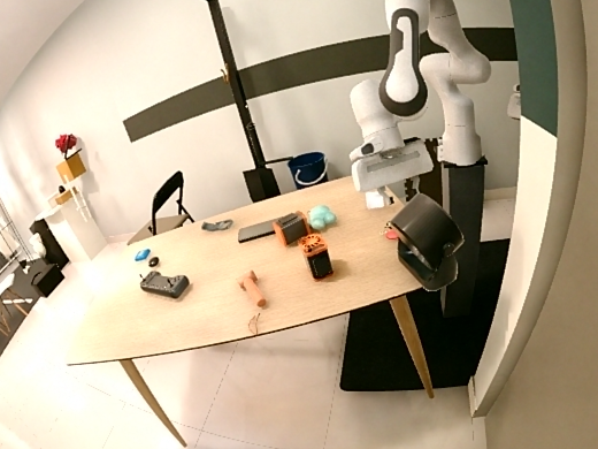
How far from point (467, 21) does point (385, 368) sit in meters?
2.14

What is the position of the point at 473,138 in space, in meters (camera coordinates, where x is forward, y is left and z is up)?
(0.872, -0.598, 0.301)

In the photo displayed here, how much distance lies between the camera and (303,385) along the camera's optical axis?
1.26 metres

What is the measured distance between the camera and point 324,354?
4.542 feet

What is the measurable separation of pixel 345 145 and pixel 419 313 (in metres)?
1.31

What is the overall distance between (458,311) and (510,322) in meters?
0.77

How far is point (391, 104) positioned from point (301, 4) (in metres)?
1.67

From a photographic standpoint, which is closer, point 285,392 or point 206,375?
point 285,392

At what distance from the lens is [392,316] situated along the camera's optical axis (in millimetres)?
1458

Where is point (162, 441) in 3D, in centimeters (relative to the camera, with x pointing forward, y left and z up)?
(110.2, 70.4, -107.9)

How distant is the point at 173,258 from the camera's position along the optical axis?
104.3cm

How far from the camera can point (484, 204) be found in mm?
2037

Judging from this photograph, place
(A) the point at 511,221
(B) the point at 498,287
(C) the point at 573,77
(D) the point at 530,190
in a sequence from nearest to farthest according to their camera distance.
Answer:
1. (C) the point at 573,77
2. (D) the point at 530,190
3. (B) the point at 498,287
4. (A) the point at 511,221

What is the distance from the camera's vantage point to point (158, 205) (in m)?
1.42

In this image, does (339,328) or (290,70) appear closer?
(339,328)

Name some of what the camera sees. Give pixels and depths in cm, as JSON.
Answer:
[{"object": "power bank", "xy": [260, 229], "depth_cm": 100.7}, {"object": "handheld controller", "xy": [152, 284], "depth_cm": 85.3}, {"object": "black round fan", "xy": [416, 219], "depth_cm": 55.0}, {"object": "teal plush toy", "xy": [316, 222], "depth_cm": 91.9}, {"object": "grey orange box", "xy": [290, 230], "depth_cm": 88.2}]

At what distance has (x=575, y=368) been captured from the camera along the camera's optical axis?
0.31m

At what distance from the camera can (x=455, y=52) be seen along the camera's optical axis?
2.324 feet
